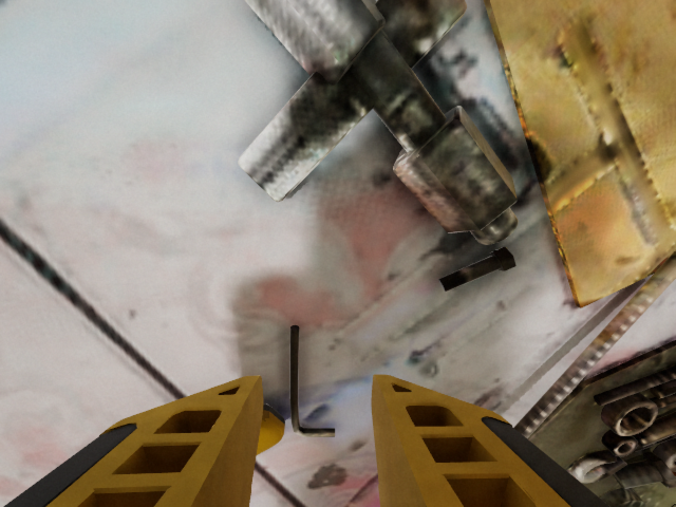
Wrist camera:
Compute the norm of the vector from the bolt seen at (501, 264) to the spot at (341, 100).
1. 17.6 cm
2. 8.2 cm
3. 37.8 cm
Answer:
2.
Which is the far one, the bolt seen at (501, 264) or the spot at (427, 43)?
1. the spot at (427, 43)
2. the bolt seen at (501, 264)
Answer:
2.
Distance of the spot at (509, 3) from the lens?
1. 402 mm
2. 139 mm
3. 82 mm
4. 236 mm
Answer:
3.
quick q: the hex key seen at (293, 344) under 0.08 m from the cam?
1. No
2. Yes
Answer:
1.
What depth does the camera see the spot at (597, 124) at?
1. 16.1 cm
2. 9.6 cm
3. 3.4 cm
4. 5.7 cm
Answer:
2.
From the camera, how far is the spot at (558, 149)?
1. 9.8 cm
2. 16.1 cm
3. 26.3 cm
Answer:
1.
